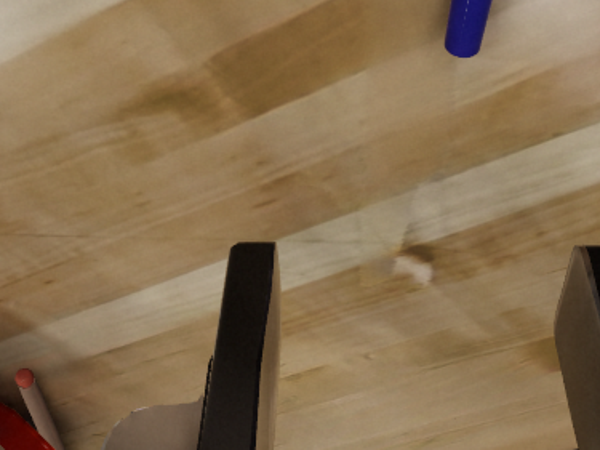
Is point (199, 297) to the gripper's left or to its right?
Left.
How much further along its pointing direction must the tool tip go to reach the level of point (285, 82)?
Approximately 11.7 centimeters.
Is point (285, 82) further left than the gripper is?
Yes.
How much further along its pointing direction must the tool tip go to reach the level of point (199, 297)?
Approximately 12.2 centimeters.
